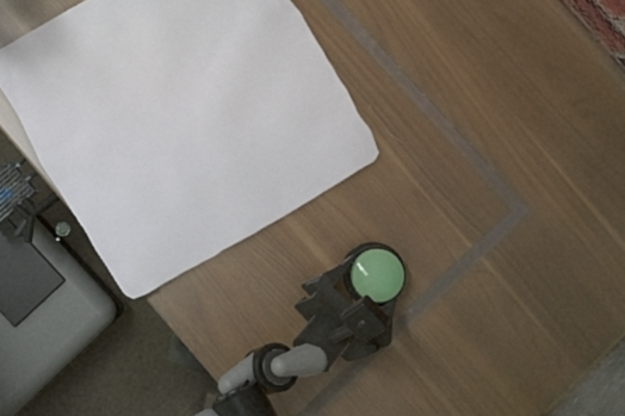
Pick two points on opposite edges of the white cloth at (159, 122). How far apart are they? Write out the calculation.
True size ~ 41.8 cm
Opposite edges: (54, 183), (312, 34)
Size in the image = sqrt((312 - 54)**2 + (183 - 34)**2) = 298 px
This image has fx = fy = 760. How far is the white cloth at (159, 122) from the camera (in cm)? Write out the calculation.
Depth = focal length * true size / size in the image = 760 * 41.8 / 298 = 106.6 cm
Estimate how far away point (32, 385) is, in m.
1.668
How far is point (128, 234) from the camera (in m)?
1.043
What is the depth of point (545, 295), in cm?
108.0
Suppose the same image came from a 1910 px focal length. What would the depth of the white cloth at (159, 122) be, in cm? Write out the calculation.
Depth = focal length * true size / size in the image = 1910 * 41.8 / 298 = 267.9 cm
